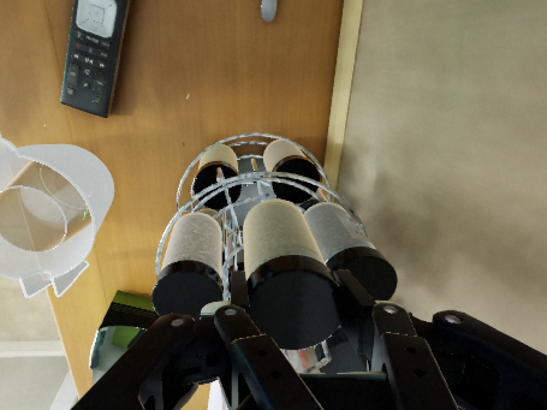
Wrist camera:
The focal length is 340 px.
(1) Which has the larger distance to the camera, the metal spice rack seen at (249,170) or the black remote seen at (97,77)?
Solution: The metal spice rack.
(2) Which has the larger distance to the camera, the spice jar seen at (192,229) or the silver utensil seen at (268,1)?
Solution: The silver utensil.
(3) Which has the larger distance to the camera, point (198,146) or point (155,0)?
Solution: Point (198,146).
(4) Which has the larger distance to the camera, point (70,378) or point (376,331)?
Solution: Point (70,378).
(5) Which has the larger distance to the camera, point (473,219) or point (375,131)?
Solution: Point (375,131).
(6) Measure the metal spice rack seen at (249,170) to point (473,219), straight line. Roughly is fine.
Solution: 25 cm.
